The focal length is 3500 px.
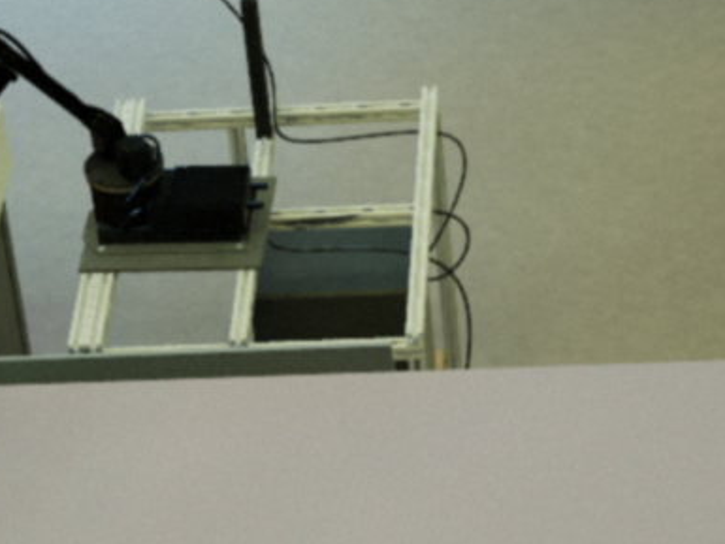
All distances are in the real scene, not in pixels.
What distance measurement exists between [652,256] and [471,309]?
0.292 metres

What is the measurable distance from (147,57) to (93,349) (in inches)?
68.02

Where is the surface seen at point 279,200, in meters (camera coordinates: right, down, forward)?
(-0.129, -0.112, 5.461)

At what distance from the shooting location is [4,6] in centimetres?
601.7

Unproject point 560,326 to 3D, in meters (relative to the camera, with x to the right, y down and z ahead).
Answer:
(0.289, 0.080, 5.132)

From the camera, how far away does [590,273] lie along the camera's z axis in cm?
523.2

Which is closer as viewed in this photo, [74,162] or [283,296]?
[283,296]

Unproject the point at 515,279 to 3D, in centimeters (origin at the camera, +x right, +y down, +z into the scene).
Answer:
(22.8, 1.1, 523.7)

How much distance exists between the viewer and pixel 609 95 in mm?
5626

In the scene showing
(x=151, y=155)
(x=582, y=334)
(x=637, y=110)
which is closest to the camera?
(x=151, y=155)

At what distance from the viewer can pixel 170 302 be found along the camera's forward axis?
207.24 inches

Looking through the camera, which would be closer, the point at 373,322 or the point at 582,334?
the point at 373,322

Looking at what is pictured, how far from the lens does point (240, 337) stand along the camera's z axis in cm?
416.7

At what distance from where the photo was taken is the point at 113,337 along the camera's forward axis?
204.79 inches

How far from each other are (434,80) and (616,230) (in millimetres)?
535

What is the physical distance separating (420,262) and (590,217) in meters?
1.127

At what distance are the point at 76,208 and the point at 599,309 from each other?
2.884ft

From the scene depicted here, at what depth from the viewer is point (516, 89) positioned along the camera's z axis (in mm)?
5663

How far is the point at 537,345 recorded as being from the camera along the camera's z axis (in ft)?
16.729

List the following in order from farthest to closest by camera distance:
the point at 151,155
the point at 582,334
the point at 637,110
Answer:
the point at 637,110 > the point at 582,334 > the point at 151,155

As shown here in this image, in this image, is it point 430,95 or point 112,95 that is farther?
point 112,95

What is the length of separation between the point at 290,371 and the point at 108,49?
2003 mm

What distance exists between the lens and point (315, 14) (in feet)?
19.383
